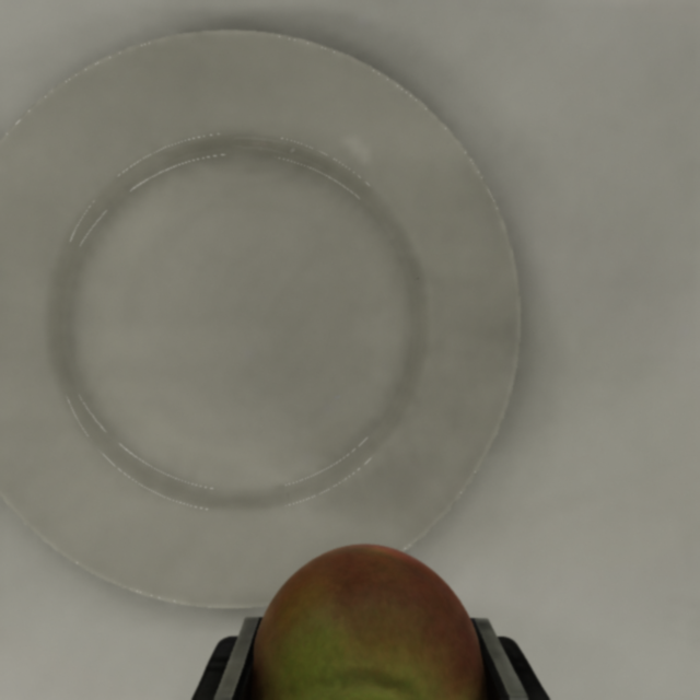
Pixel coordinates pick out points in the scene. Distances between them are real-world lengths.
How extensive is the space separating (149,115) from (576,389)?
0.245 m

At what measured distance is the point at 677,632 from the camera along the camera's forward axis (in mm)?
247

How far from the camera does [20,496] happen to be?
20.3 centimetres

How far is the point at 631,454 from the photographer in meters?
0.244

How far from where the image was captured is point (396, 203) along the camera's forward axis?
21.6 cm

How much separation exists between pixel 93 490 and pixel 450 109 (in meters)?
0.251

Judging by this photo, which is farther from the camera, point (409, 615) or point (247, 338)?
point (247, 338)

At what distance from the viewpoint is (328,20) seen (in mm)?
232

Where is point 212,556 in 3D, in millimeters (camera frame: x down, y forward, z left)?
(94, 212, 63)

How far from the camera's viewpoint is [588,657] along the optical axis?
246mm

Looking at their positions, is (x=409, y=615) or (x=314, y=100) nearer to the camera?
(x=409, y=615)

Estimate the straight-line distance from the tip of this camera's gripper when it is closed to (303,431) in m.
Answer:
0.094

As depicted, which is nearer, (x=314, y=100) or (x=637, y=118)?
(x=314, y=100)

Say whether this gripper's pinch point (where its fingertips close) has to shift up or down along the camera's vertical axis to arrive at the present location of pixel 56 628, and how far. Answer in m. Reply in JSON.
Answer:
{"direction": "down", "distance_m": 0.046}

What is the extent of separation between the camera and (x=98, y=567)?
20.5 cm

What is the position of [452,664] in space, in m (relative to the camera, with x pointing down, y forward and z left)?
(0.079, 0.116, -0.026)

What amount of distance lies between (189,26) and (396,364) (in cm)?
19.6

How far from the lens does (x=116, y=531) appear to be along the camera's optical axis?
20.9 centimetres

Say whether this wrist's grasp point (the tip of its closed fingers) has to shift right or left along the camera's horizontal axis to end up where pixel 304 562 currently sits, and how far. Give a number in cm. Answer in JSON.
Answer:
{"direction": "left", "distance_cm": 2.6}

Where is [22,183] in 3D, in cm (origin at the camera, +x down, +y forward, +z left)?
(-7.3, 20.3, 14.3)

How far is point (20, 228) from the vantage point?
0.674 ft

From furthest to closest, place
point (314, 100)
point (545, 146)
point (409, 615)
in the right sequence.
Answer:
1. point (545, 146)
2. point (314, 100)
3. point (409, 615)

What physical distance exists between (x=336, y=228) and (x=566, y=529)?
0.642 ft

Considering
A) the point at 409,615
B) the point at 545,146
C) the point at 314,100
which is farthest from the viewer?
the point at 545,146

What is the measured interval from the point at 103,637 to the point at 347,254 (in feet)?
0.753

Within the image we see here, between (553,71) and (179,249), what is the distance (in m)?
0.208

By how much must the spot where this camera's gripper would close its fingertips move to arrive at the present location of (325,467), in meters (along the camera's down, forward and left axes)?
(-0.038, 0.072, 0.017)
